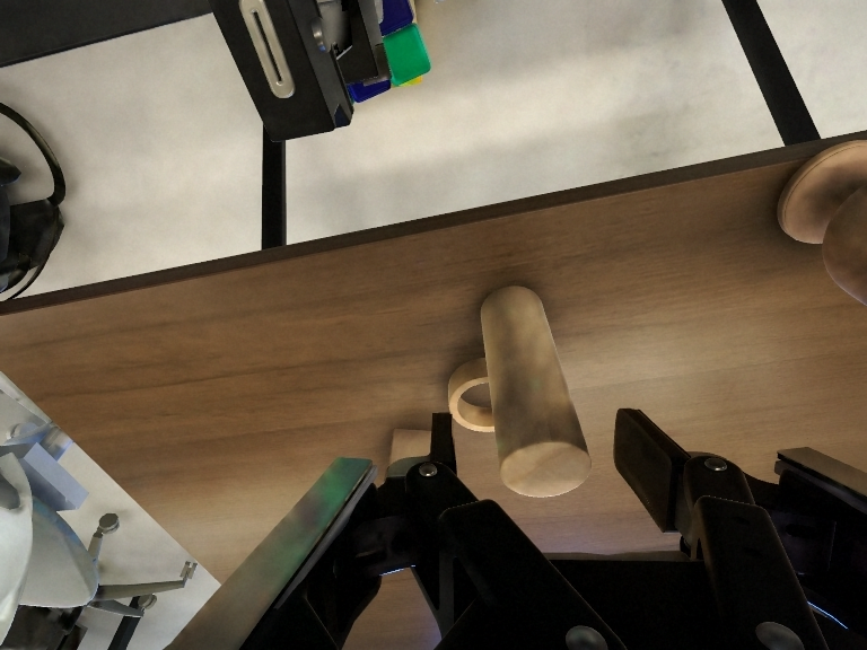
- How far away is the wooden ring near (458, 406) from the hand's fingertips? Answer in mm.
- The straight-line distance between the gripper tips and the wooden ring near (458, 406) is 87 mm.
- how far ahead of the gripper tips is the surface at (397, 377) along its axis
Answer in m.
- Along the gripper's pointing direction, the surface at (397, 377) lies ahead of the fingertips by 0.086 m.
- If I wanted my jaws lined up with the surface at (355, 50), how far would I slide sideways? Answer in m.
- In the left-right direction, the surface at (355, 50) is displaced from the claw by 0.065 m left.
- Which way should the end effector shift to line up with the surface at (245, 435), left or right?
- From the hand's current position, the surface at (245, 435) is to the left.
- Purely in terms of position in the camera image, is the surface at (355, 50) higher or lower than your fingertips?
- The surface at (355, 50) is higher in the camera image.
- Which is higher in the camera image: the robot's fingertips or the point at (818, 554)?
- In the camera image, the robot's fingertips appear higher than the point at (818, 554).
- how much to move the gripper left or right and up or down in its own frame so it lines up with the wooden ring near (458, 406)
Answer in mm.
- To center the wooden ring near (458, 406) on the tool axis, the gripper moves 22 mm left and 24 mm down.
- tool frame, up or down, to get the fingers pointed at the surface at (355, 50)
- For pointing at the surface at (355, 50), the required vertical shift in the end effector's frame is up.
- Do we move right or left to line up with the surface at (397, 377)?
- Horizontally, the surface at (397, 377) is offset from the gripper to the left.
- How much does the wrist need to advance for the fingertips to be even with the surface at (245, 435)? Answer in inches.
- The axial distance from the jaws to the surface at (245, 435) is 4.2 in.
